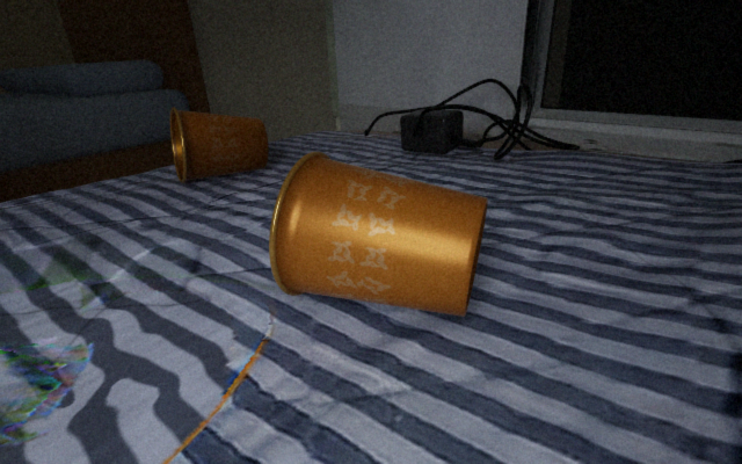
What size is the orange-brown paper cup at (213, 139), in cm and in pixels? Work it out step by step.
True size ≈ 10.2 cm
Opposite edges: (171, 145), (266, 132)
Size in the image = √((266 − 171)² + (145 − 132)²) = 96 px
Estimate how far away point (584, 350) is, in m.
0.16
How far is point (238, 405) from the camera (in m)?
0.14
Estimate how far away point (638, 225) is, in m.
0.25
